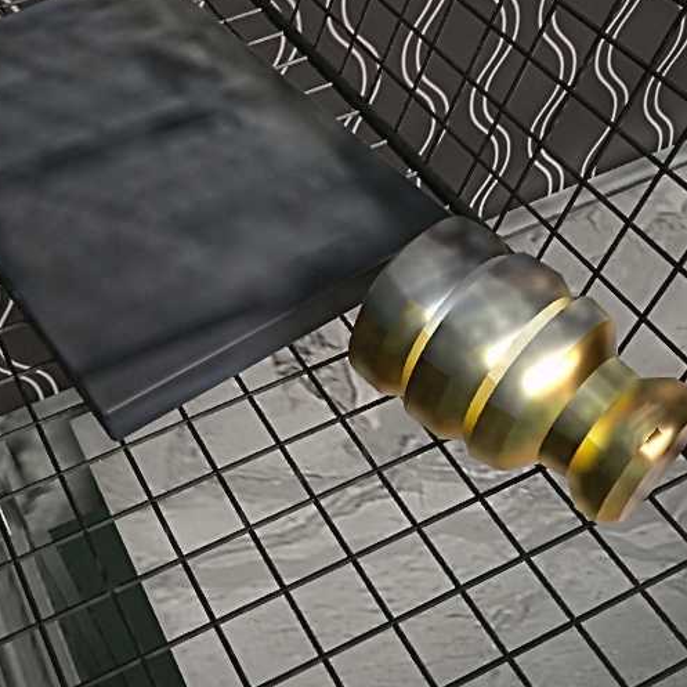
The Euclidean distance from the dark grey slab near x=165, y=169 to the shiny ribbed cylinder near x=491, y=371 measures 85 millimetres.
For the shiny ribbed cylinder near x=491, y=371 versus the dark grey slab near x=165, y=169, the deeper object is the dark grey slab.
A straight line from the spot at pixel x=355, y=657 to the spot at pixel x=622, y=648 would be 110 millimetres long.
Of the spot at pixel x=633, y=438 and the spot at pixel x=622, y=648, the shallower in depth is the spot at pixel x=633, y=438.
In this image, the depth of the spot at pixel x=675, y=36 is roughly 614 millimetres.
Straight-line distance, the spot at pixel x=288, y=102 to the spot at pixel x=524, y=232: 399 millimetres.
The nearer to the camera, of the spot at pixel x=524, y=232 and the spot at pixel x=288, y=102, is the spot at pixel x=288, y=102.
